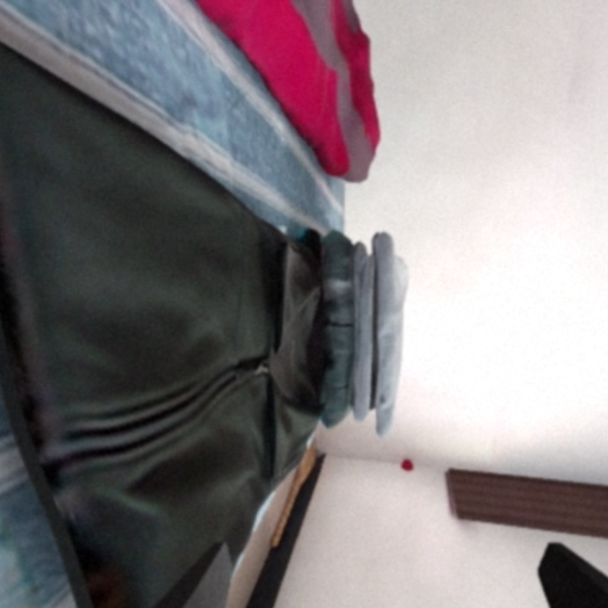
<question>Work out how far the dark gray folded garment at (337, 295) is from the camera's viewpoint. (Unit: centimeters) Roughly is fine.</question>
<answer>44 cm</answer>
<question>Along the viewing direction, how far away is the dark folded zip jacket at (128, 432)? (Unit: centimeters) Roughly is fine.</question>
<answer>13 cm</answer>
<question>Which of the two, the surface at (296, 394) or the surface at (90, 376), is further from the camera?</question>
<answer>the surface at (296, 394)</answer>
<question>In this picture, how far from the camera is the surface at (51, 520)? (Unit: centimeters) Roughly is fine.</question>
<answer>12 cm</answer>
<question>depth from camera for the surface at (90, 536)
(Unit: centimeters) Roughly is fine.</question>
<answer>11 cm</answer>
